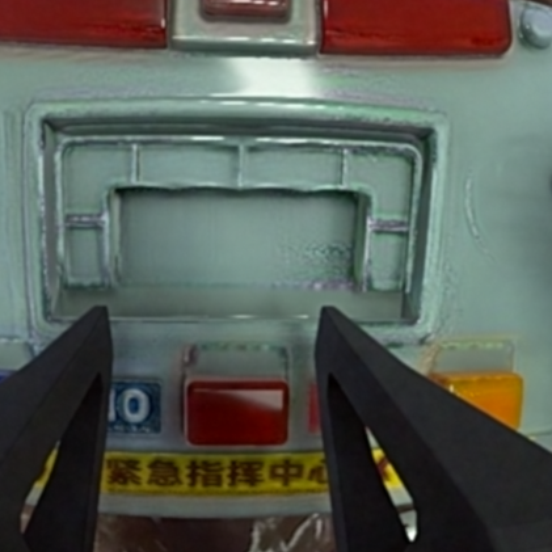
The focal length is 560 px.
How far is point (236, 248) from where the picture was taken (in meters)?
0.159

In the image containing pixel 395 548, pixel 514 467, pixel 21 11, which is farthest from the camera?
pixel 21 11

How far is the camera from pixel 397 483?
169 millimetres

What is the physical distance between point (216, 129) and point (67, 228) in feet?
0.157

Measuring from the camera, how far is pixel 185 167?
142 millimetres

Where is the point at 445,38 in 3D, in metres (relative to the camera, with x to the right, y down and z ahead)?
(0.045, -0.062, 0.135)

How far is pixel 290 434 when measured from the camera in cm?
15.5

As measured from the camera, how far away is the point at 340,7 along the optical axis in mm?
129

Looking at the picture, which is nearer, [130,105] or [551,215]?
[130,105]

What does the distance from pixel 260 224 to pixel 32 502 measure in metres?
0.113

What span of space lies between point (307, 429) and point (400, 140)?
0.283 ft

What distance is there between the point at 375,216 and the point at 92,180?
7.6cm

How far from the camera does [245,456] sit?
161mm

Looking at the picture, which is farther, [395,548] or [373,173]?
[373,173]

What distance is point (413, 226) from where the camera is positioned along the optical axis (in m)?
0.151

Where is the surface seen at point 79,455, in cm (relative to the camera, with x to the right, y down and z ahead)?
(-3.7, 3.4, 9.9)

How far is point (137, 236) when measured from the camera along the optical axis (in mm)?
154

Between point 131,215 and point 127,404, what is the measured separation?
0.053 m

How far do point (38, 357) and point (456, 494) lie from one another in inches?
2.58

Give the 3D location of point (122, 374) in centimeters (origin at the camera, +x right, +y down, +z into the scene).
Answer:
(-4.2, 2.7, 14.9)

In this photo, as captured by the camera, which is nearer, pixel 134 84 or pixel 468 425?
pixel 468 425

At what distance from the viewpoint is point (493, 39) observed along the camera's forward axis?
13.8 centimetres

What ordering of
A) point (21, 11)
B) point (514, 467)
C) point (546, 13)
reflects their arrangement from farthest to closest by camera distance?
point (546, 13) > point (21, 11) > point (514, 467)
